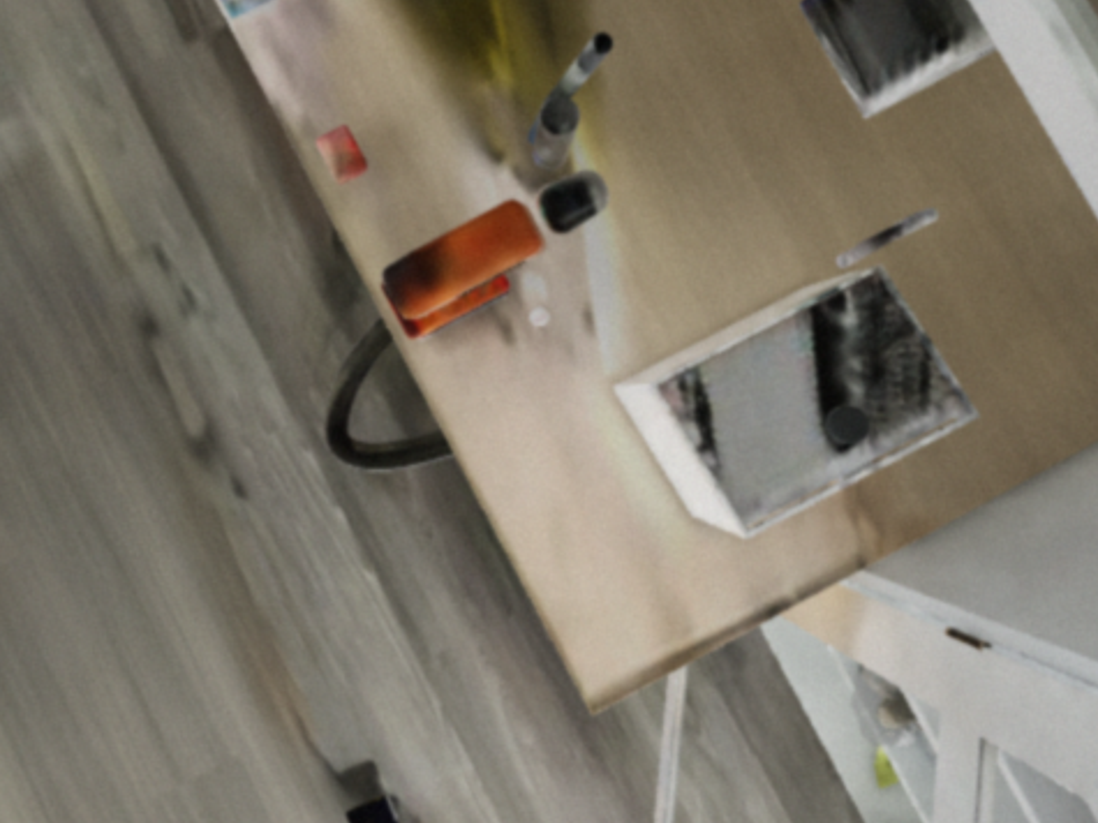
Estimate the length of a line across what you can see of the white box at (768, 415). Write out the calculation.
Actual span ≈ 27.1 cm
Endpoints: (663, 471), (926, 333)
Span in the image = √((926 - 663)² + (471 - 333)²) = 297 px
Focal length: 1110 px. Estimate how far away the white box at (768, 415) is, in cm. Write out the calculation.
Distance = focal length × actual span / span in the image = 1110 × 27.1 / 297 = 101.3 cm
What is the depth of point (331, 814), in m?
1.989
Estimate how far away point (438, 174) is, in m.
1.150
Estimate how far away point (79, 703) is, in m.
2.009
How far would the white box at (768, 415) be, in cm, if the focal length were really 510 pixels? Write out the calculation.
Distance = focal length × actual span / span in the image = 510 × 27.1 / 297 = 46.5 cm
